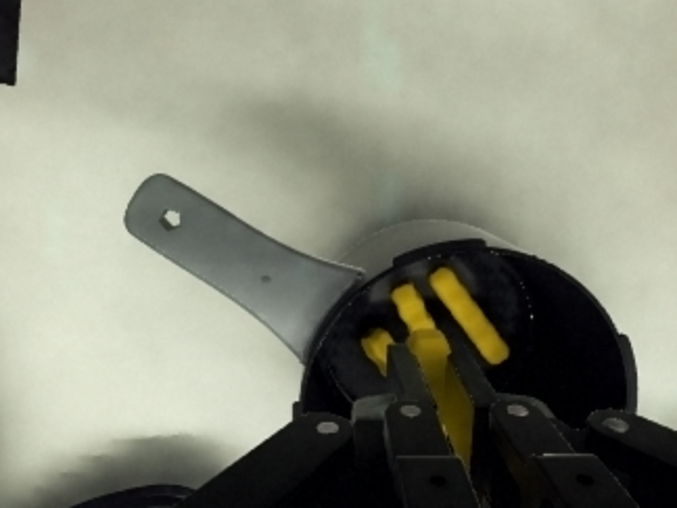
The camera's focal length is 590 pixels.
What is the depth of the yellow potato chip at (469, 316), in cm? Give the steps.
Actual span ≈ 5.3 cm
Edges: (434, 267), (502, 361)
Span in pixels = √((502 - 434)² + (361 - 267)²) = 116 px
Depth = focal length × actual span / span in pixels = 590 × 5.3 / 116 = 27.0 cm
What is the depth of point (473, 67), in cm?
25.3
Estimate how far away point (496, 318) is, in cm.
27.1
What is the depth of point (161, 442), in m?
0.28
